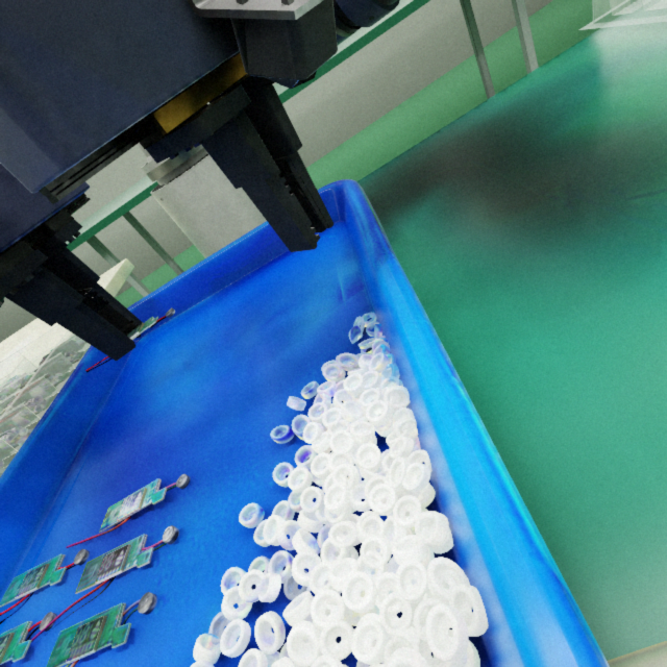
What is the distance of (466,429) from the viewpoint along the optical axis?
0.093 metres

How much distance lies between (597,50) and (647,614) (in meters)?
0.357

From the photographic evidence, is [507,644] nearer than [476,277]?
Yes

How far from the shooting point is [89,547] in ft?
0.583

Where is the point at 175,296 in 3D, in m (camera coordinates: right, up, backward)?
(-0.135, 0.032, -0.340)

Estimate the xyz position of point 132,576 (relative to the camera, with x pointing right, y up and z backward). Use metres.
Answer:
(-0.076, -0.093, -0.152)

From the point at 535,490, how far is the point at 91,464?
235mm

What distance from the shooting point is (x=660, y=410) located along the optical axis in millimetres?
103

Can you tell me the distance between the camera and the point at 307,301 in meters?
0.239

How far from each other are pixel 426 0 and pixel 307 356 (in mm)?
1927

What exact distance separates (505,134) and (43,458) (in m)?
0.358

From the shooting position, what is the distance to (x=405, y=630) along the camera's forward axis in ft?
0.280

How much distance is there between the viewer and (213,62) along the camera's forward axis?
0.125 m

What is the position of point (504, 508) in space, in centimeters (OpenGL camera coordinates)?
(3.3, -3.4, -7.7)

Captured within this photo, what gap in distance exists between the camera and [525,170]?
8.70 inches

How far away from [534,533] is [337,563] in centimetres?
5.3

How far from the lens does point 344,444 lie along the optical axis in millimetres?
134

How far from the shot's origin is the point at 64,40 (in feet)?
0.313

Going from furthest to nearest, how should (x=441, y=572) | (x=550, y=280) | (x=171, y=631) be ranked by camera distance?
(x=550, y=280) → (x=171, y=631) → (x=441, y=572)

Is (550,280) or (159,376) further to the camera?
(159,376)

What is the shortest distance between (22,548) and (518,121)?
388 millimetres

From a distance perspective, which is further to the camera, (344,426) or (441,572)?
(344,426)

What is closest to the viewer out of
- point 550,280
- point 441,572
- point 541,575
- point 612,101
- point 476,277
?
point 541,575
